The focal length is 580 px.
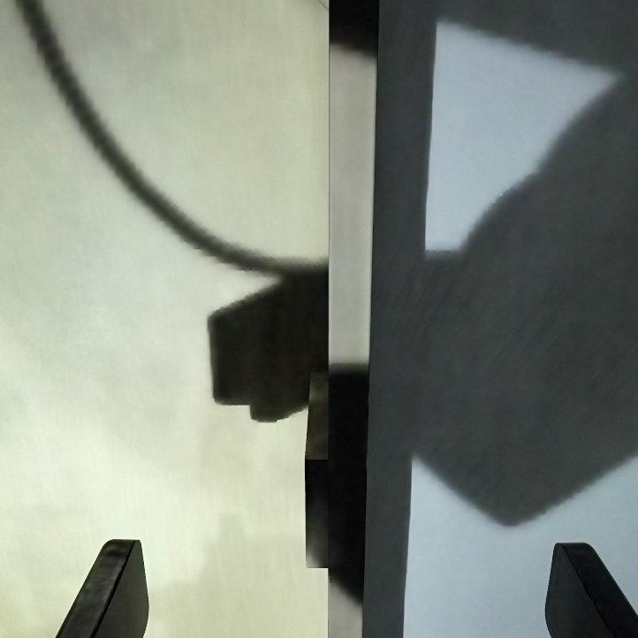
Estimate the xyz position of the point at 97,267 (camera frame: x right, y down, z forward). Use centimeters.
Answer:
(-6.4, -1.5, 16.8)

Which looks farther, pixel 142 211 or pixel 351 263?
pixel 142 211

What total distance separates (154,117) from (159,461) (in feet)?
0.351

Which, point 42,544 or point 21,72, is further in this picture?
point 42,544

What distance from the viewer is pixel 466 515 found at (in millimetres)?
200

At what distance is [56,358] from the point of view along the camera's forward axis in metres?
0.178

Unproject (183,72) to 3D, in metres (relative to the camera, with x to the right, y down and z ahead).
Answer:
(-0.036, -0.065, 0.151)

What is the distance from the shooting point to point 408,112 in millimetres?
158

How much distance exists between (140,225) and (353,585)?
11.1 centimetres

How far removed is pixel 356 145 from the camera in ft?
0.355

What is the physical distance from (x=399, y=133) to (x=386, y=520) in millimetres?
128

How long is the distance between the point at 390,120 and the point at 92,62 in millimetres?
80

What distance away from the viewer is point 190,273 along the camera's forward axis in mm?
169

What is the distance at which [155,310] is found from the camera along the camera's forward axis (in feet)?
0.567

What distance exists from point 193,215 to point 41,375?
0.071 meters

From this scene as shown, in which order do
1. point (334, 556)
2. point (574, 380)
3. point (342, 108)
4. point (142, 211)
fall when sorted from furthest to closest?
1. point (574, 380)
2. point (142, 211)
3. point (334, 556)
4. point (342, 108)

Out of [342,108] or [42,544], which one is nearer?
[342,108]

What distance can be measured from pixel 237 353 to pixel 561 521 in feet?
0.415

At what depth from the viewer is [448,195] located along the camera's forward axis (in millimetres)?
165

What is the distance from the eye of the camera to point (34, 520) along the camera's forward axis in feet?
0.647

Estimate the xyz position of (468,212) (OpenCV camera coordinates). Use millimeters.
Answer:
(43, -31, 167)

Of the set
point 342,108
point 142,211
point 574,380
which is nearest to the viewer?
point 342,108

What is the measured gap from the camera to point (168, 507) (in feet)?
0.641
